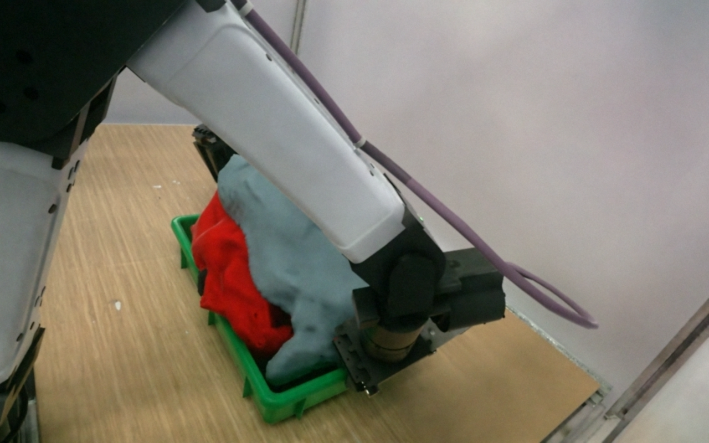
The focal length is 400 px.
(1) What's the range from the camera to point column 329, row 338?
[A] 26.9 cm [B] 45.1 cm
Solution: B
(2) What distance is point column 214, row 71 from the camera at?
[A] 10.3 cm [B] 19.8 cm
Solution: B
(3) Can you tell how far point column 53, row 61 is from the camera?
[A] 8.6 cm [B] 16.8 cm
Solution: B
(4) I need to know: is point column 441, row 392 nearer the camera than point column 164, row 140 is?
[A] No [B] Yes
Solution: B
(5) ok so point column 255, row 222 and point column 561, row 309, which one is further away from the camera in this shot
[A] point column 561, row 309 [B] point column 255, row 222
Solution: B
